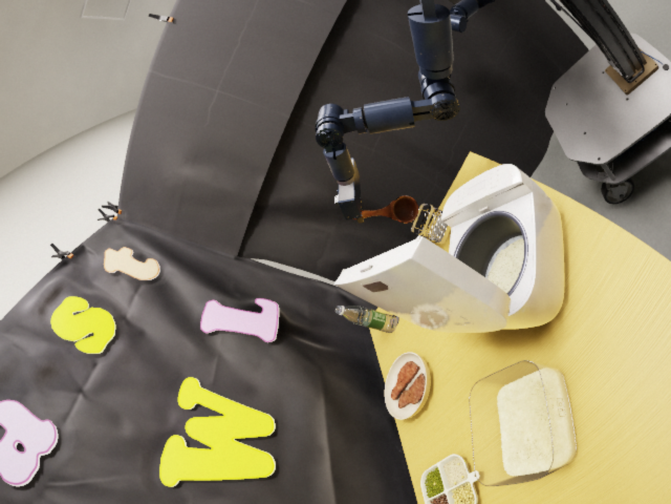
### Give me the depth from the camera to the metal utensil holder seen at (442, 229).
The photo places the metal utensil holder seen at (442, 229) at a depth of 36.3 inches.

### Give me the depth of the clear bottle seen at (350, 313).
The photo places the clear bottle seen at (350, 313) at a depth of 39.4 inches.

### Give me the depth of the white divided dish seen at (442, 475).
The photo places the white divided dish seen at (442, 475) at a depth of 21.9 inches.

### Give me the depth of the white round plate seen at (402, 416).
The photo places the white round plate seen at (402, 416) at a depth of 31.4 inches.

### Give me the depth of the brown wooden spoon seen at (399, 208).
The photo places the brown wooden spoon seen at (399, 208) at a depth of 36.9 inches.

